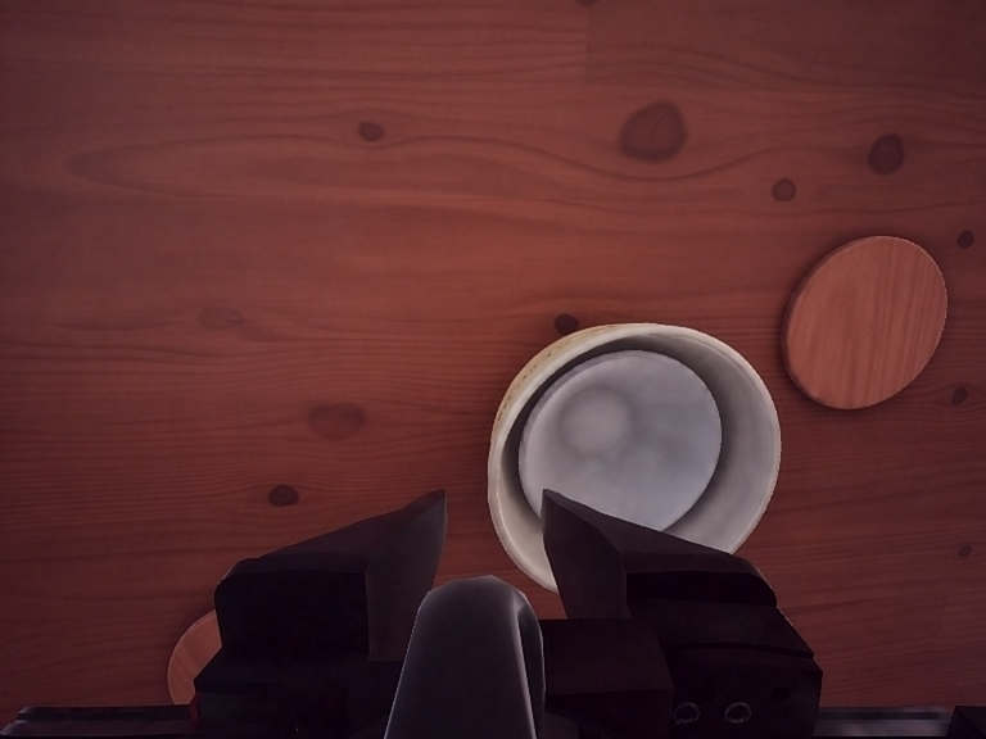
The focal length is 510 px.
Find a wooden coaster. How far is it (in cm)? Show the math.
Pixel: (864, 304)
Opposite edges: (798, 388), (930, 256)
Apparent span = √((930 - 798)² + (388 - 256)²) = 187 px
Real span ≈ 8.8 cm
Depth = focal length · real span / apparent span = 510 · 8.8 / 187 = 24.0 cm
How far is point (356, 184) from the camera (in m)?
0.21
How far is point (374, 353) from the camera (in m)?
0.23
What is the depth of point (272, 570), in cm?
9.3
